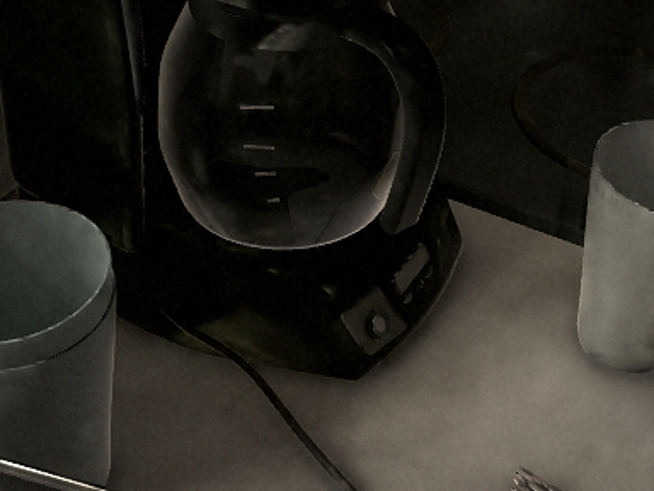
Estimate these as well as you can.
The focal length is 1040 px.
Prompt: the depth at the coffee jug at column 244, row 104?
Response: 51.0 centimeters

Prompt: the depth at the cup at column 2, row 283?
Response: 49.0 centimeters

Prompt: the depth at the black power cord at column 317, row 452?
Response: 52.5 centimeters

Prompt: the depth at the spot at column 273, row 147?
Response: 51.6 centimeters

Prompt: the depth at the spot at column 19, row 92?
Response: 55.6 centimeters

Prompt: the depth at the spot at column 634, row 157?
Response: 57.8 centimeters

